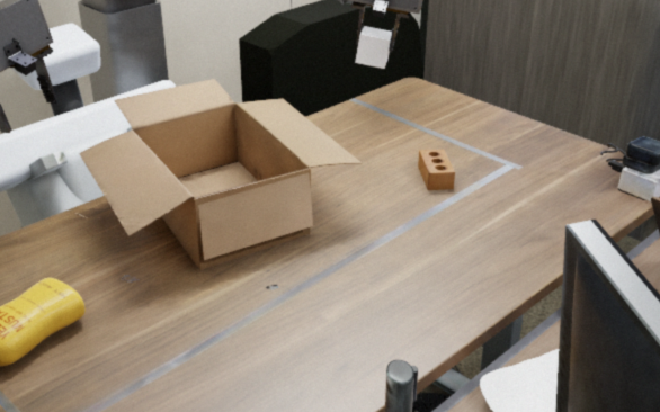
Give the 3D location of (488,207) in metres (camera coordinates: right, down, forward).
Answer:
(0.291, 0.003, 1.488)

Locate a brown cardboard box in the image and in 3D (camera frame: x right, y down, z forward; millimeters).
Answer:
(235, 166), at (-187, -80, 1611)

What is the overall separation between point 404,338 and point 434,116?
781 millimetres

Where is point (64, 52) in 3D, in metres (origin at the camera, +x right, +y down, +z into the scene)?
(-0.566, -0.328, 1.723)

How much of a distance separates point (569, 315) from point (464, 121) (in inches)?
47.36

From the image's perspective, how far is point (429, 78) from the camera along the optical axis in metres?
3.426

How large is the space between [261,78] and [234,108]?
123.6 centimetres

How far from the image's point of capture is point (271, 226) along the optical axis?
133.7 centimetres

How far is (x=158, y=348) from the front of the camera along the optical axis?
1150 millimetres

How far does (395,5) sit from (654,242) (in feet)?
2.291

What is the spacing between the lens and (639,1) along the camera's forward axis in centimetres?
265.9

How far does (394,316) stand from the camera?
1.213 metres

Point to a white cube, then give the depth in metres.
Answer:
(374,52), 1.734 metres

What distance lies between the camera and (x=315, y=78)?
2.890m

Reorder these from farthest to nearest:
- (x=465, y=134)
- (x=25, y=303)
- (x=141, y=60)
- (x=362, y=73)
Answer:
(x=362, y=73)
(x=141, y=60)
(x=465, y=134)
(x=25, y=303)

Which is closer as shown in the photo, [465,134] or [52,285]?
[52,285]

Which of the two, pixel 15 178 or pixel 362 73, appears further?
pixel 362 73

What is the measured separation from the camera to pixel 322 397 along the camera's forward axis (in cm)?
106.7

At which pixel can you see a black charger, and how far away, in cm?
(649,155), 147.4 cm

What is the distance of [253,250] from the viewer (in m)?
1.354
